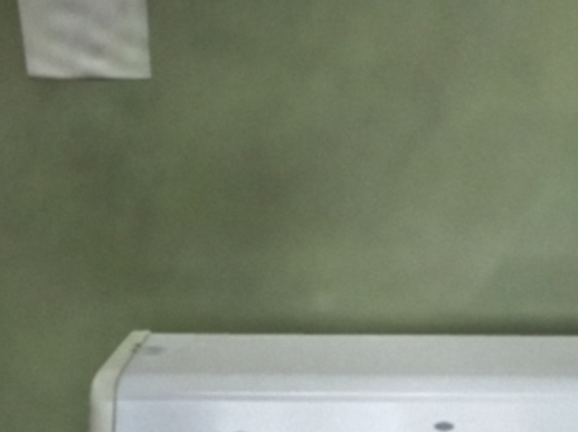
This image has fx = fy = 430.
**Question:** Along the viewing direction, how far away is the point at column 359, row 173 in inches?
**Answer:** 10.8

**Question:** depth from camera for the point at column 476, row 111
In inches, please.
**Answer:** 10.9

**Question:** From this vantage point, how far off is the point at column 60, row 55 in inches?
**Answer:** 10.1

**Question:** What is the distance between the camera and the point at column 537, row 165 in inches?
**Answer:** 11.1

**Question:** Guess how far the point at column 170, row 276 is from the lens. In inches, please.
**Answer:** 10.5

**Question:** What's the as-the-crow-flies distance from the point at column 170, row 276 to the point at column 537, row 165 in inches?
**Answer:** 9.1

